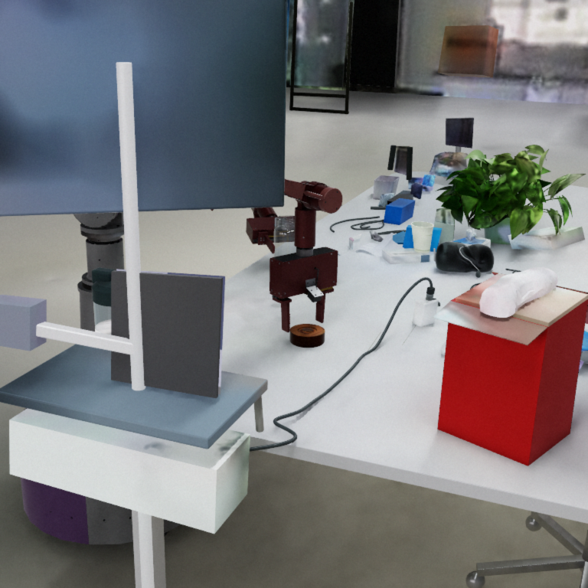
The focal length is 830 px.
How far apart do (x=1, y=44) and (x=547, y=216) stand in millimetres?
2351

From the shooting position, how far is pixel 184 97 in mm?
1244

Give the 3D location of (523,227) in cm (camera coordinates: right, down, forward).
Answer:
(69.1, -20.2, 249.5)

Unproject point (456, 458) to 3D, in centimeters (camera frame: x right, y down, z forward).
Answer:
(27.6, 28.0, 140.6)

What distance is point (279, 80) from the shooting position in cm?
126.8

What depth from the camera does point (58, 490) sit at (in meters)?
2.250

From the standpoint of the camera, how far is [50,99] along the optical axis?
47.31 inches

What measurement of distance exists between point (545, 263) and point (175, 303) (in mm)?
1558

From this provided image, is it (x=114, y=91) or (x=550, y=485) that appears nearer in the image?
(x=114, y=91)

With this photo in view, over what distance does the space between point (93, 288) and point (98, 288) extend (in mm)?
14

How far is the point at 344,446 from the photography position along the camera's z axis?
1.438 meters

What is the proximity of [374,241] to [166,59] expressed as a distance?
5.119 ft

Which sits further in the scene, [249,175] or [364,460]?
[364,460]

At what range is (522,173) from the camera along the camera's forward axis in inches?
100.37

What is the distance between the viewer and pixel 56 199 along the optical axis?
4.100 feet

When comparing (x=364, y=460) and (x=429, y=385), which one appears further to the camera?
(x=429, y=385)

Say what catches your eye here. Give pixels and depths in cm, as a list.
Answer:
- red cardboard box (533, 393): 135.4 cm
- thick dark cable (348, 372): 171.7 cm
- brown wooden lid (297, 334): 185.3 cm
- green leafy potted plant (492, 200): 252.6 cm

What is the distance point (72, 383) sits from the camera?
135.7 cm
